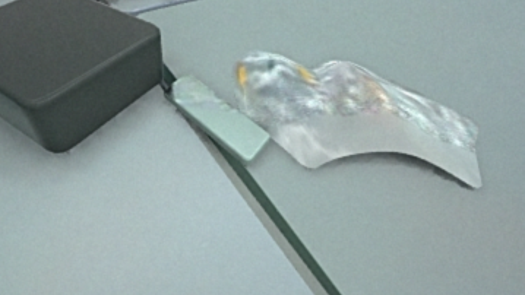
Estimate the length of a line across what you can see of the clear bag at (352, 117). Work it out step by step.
Actual size ≈ 19.9 cm
Opposite edges: (235, 102), (477, 133)
Apparent size = √((477 − 235)² + (133 − 102)²) = 244 px
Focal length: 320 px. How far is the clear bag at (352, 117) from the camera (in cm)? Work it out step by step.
Depth = focal length × actual size ÷ apparent size = 320 × 19.9 ÷ 244 = 26.1 cm
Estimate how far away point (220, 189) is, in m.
0.213
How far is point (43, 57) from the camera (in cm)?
21.5
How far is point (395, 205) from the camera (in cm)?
21.2
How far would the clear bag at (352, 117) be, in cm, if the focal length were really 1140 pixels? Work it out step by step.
Depth = focal length × actual size ÷ apparent size = 1140 × 19.9 ÷ 244 = 93.0 cm
